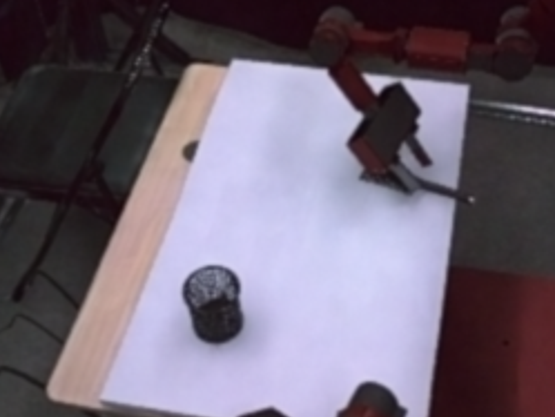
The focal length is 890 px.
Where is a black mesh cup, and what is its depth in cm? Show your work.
Location: (228, 324)
Opposite edges: (209, 265), (215, 342)
Apparent span = sqrt((215 - 209)^2 + (342 - 265)^2) = 77 px
Real span: about 12.4 cm
Depth = focal length * real span / apparent span = 890 * 12.4 / 77 = 143.3 cm
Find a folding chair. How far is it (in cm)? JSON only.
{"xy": [96, 119], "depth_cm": 205.2}
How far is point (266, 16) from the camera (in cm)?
265.6
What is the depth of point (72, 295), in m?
2.246
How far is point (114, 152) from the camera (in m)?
1.992
